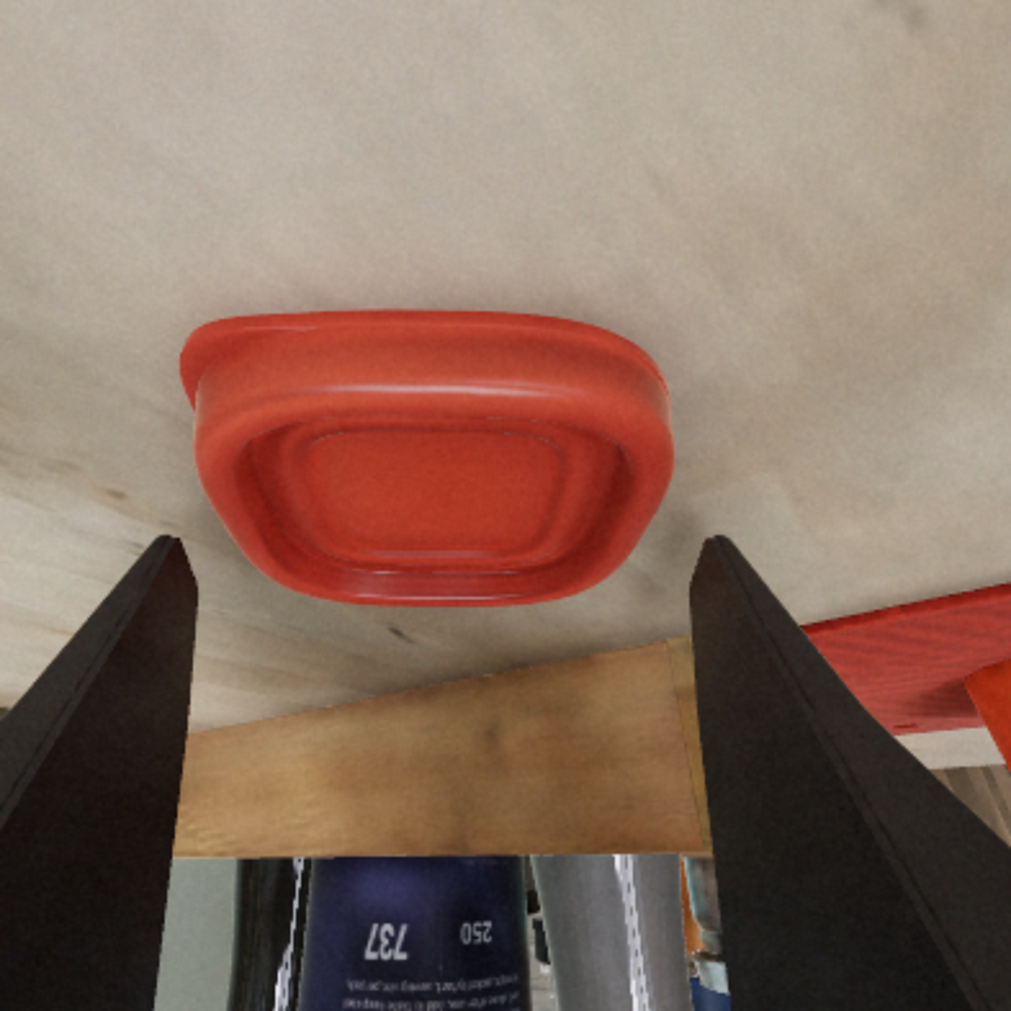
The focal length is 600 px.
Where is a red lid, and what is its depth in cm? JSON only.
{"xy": [317, 446], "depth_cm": 8.4}
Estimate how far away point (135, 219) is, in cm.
6.0
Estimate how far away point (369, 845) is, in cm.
20.4
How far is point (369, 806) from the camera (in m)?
0.211
